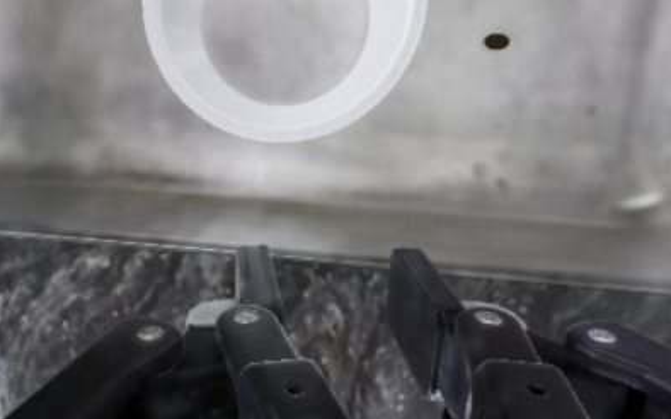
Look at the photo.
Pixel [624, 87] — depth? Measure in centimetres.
roughly 35.6 cm
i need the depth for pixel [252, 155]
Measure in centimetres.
roughly 34.5 cm
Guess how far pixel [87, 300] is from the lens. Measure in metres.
roughly 0.218 m
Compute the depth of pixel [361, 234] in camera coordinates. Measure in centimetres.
roughly 26.3 cm
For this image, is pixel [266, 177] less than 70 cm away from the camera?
yes
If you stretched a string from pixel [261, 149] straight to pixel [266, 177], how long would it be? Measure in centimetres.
roughly 1.7 cm
